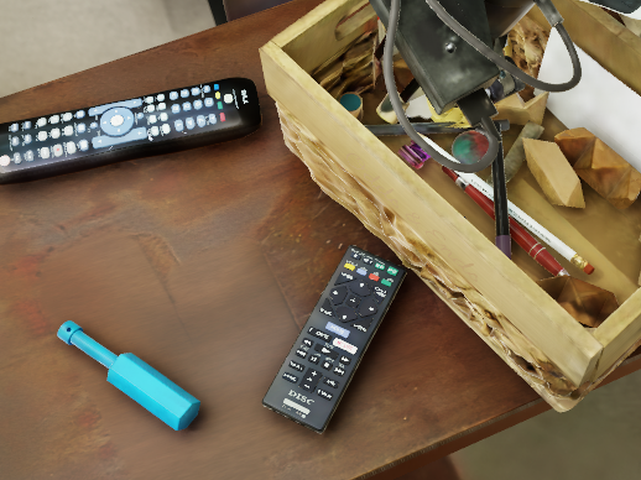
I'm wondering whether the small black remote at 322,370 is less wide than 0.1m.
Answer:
Yes.
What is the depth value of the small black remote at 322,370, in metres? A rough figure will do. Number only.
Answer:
0.66
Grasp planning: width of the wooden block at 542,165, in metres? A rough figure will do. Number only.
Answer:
0.03
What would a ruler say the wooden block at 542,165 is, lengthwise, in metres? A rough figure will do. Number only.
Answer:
0.06
